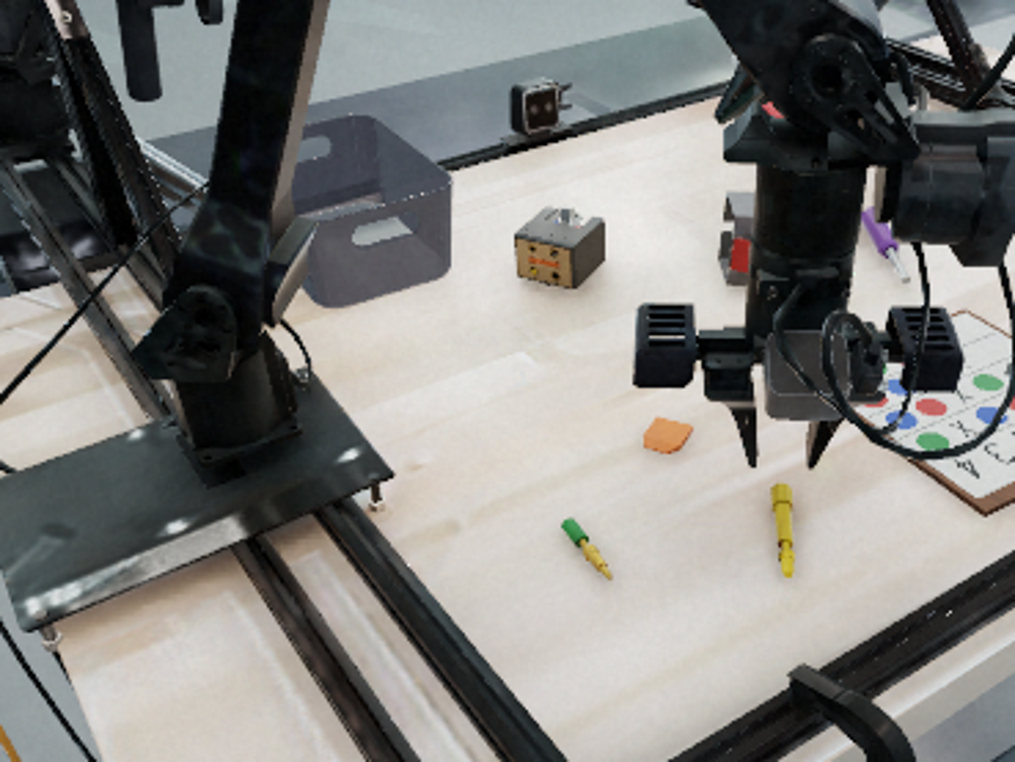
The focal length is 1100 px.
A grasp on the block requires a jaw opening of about 7.6 cm.
